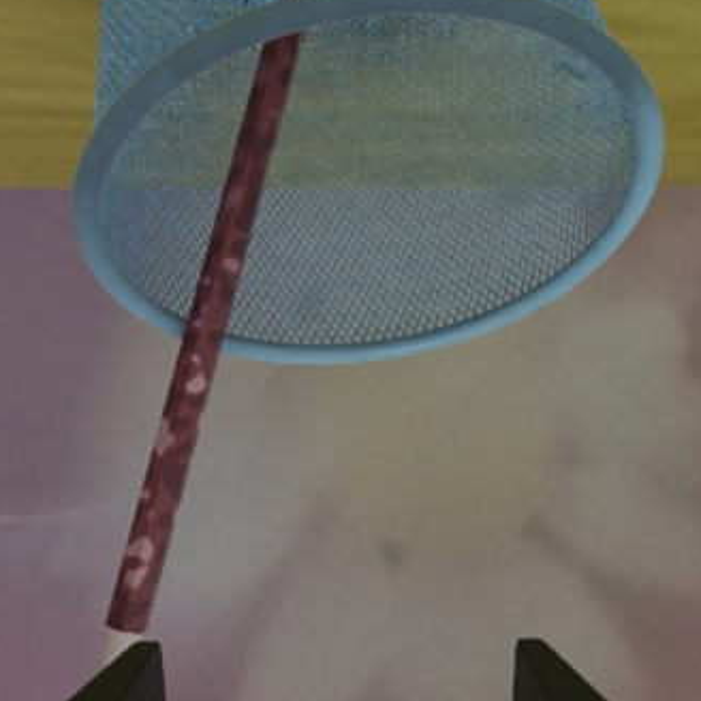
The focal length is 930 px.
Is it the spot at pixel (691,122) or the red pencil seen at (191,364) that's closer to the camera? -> The red pencil seen at (191,364).
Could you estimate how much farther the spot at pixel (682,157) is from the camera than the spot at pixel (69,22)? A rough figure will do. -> Roughly 8 cm.
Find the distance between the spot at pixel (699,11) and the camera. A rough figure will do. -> Roughly 25 cm.
